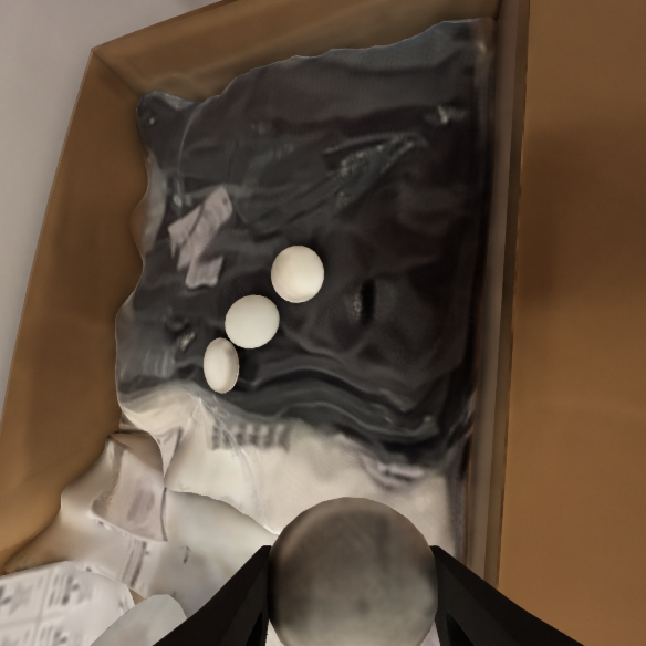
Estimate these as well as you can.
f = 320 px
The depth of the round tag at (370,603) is 7.7 centimeters.
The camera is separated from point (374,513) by 8.4 centimeters.
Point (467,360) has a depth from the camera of 21.5 centimeters.
